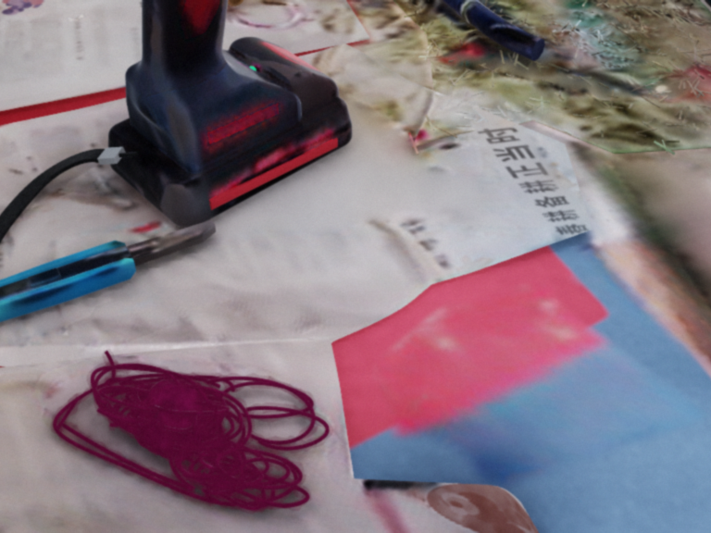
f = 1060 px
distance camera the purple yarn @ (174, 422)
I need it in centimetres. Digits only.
43.9
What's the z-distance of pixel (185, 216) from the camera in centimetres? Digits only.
54.1
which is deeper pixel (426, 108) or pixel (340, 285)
pixel (426, 108)
